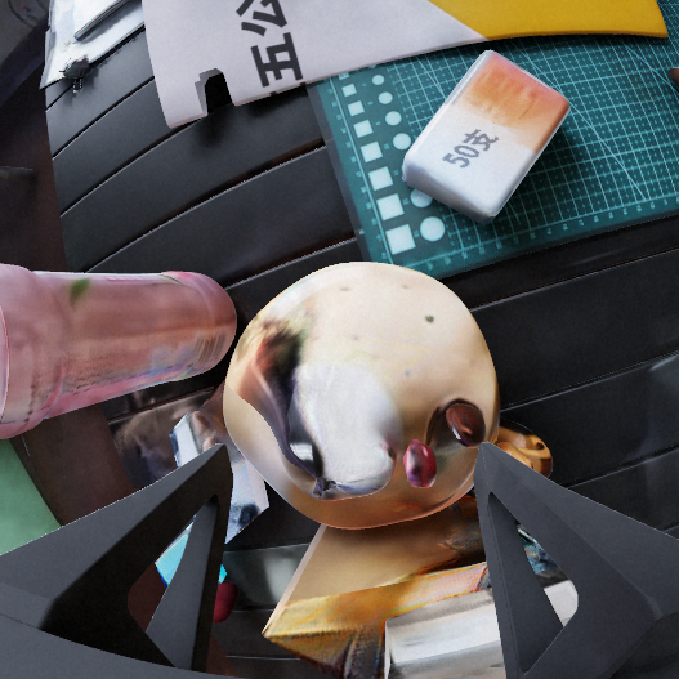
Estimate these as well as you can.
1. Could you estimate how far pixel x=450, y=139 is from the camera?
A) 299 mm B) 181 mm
B) 181 mm
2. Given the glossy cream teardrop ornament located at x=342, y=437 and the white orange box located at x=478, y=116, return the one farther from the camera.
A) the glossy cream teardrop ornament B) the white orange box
B) the white orange box
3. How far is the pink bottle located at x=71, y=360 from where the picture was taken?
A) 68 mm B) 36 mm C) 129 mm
C) 129 mm
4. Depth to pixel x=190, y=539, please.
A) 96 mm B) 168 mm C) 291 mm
A) 96 mm
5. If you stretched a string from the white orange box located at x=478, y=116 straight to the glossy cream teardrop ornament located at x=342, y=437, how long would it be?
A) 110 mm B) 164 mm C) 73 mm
B) 164 mm
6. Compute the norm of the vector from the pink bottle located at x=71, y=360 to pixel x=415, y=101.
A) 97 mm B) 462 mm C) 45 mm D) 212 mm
D) 212 mm
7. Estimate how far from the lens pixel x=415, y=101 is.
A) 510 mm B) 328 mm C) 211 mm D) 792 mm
C) 211 mm
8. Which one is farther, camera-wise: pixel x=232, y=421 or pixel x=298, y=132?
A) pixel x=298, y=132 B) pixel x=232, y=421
A) pixel x=298, y=132
